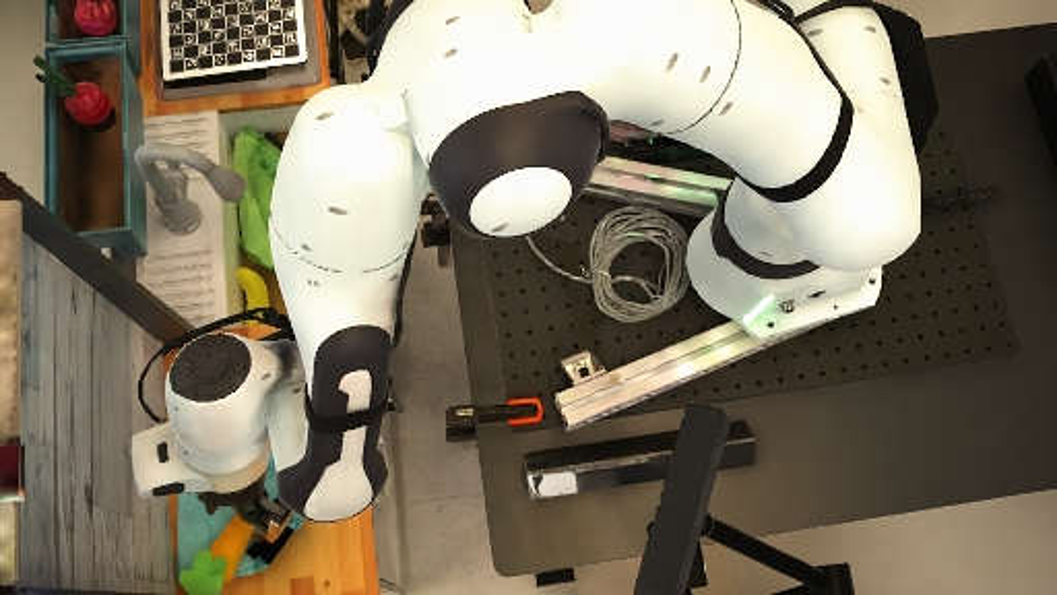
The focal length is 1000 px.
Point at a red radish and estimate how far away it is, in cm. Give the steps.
Position in the image: (93, 100)
Edge pixels: (35, 75), (109, 114)
Size in the image = √((109 - 35)² + (114 - 75)²) = 84 px
True size ≈ 9.8 cm
Depth = focal length × true size / size in the image = 1000 × 9.8 / 84 = 116.7 cm
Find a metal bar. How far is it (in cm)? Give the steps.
Position in the image: (595, 467)
Edge pixels: (600, 442), (607, 487)
Size in the image = √((607 - 600)² + (487 - 442)²) = 46 px
True size ≈ 5.1 cm
Depth = focal length × true size / size in the image = 1000 × 5.1 / 46 = 110.9 cm
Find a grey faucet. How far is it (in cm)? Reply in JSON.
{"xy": [145, 153], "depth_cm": 115.8}
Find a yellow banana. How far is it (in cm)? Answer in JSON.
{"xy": [248, 277], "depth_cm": 140.3}
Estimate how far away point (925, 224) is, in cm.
122.7
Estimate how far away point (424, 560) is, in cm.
178.1
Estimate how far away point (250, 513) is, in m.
1.09
